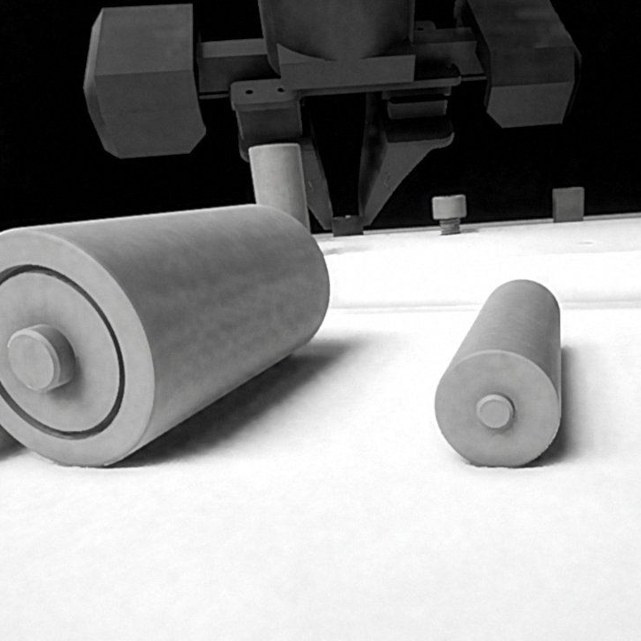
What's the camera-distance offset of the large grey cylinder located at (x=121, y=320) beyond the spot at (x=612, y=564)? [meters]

about 0.029 metres

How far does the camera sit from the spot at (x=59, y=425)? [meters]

about 0.087 metres

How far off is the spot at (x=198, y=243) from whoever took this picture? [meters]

about 0.095 metres

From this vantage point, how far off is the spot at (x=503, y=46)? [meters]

about 0.229 metres

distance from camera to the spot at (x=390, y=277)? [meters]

about 0.168 metres

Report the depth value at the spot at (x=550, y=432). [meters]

about 0.066 metres

